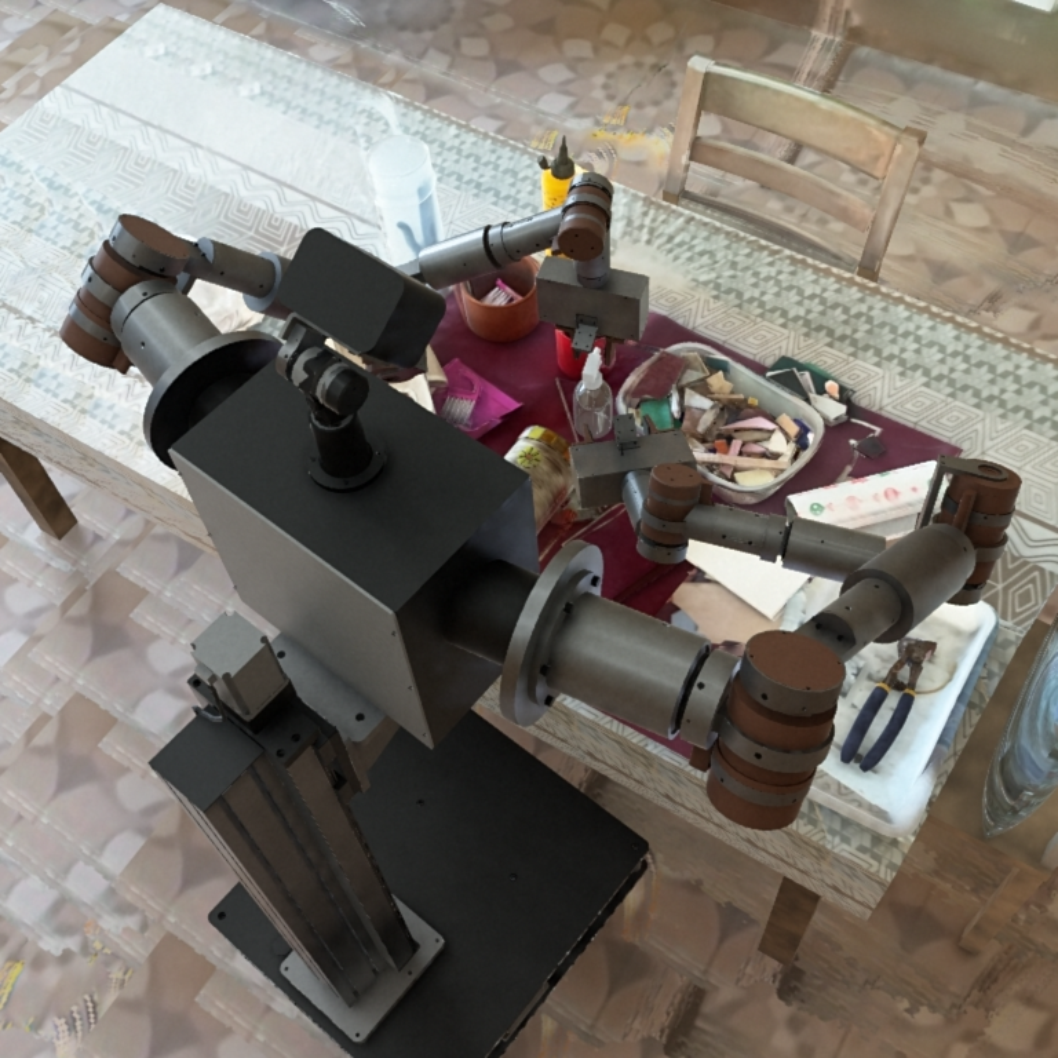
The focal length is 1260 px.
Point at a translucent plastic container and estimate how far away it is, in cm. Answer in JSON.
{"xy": [419, 225], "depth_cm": 192.8}
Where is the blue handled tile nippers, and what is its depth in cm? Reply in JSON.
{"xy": [911, 653], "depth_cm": 164.6}
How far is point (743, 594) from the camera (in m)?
1.69
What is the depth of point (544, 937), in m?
1.89
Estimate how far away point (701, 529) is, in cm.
134.7
